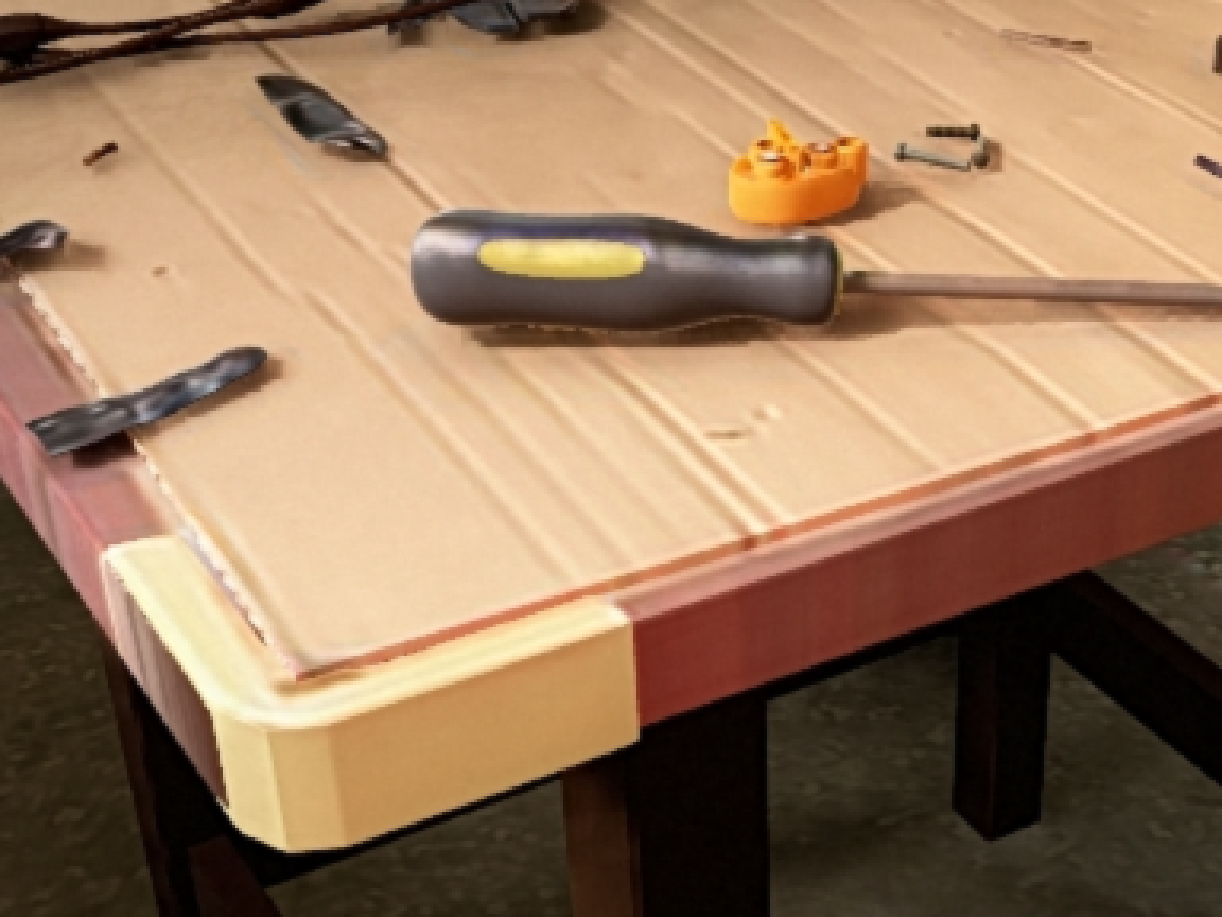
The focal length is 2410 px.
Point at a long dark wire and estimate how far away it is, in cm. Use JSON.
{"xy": [23, 23], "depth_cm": 63.2}
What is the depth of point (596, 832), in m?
0.60
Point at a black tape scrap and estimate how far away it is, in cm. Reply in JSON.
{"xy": [160, 399], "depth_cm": 48.9}
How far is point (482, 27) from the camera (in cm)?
65.0
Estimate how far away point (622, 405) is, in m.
0.49
